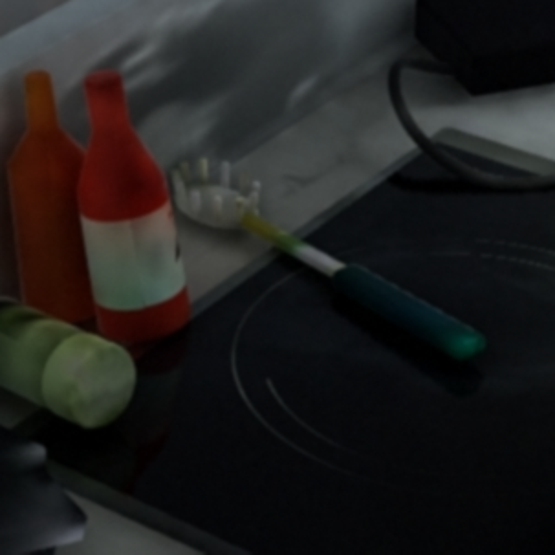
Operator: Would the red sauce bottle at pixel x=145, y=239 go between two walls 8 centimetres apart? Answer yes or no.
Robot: Yes
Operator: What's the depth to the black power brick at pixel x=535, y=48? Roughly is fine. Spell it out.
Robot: One hundred eighteen centimetres
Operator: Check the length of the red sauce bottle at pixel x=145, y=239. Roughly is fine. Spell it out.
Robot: Eleven centimetres
